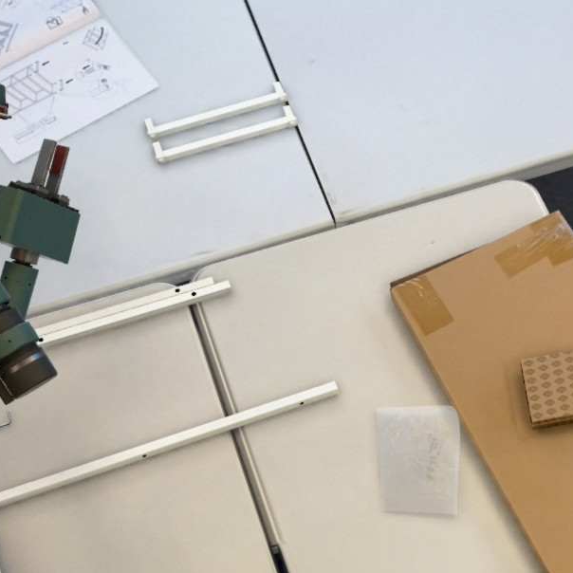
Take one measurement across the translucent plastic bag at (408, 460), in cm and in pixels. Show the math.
True size ≈ 11.9 cm
Opposite edges: (379, 460), (459, 460)
Size in the image = 459 − 379 = 80 px
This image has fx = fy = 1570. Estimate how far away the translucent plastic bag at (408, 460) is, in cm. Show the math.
Distance from the camera = focal length × true size ÷ size in the image = 1570 × 11.9 ÷ 80 = 233.5 cm
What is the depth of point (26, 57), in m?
2.815
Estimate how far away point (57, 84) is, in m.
2.777
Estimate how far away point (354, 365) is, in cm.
243.8
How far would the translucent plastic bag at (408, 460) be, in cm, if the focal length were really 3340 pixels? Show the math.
Distance from the camera = focal length × true size ÷ size in the image = 3340 × 11.9 ÷ 80 = 496.8 cm
